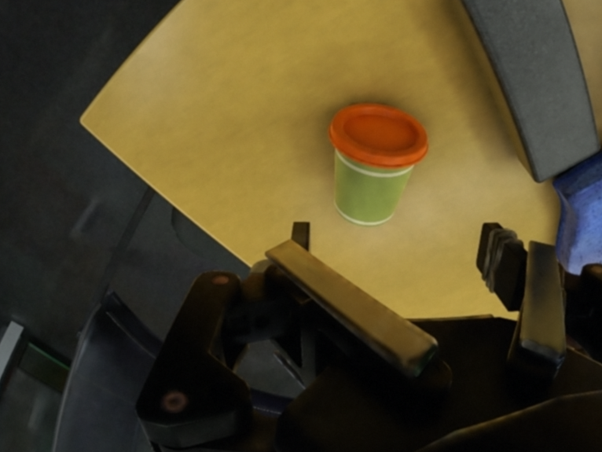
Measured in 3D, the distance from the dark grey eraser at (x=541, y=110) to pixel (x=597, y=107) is 0.076 m.
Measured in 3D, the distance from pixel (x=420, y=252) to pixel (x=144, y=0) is 1.149 m.
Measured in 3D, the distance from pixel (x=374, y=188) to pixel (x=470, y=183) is 0.090 m.
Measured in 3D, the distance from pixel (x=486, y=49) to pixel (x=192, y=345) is 0.173 m.
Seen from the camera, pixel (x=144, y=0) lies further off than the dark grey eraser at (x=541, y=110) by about 0.830 m.
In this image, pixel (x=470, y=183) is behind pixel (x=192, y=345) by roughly 0.157 m.
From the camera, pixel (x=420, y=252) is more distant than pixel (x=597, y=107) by 0.083 m.
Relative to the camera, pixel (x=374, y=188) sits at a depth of 0.195 m.
